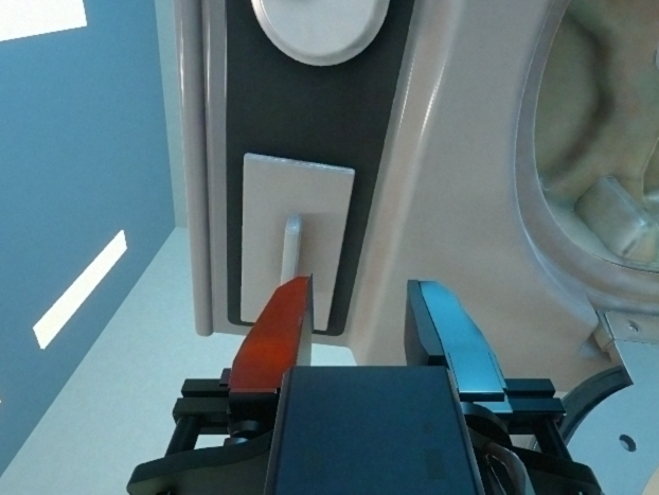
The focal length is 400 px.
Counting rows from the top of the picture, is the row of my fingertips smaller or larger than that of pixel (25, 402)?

Smaller

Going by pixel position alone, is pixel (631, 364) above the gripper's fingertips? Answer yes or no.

No

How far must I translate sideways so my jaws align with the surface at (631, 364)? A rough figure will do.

Right 14 centimeters

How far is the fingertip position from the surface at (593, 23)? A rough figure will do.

~23 centimeters

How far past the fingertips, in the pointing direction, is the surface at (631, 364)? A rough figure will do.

~3 centimeters

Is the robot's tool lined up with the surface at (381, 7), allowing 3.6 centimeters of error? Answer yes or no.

No

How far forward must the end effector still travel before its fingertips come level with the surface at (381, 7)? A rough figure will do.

~6 centimeters

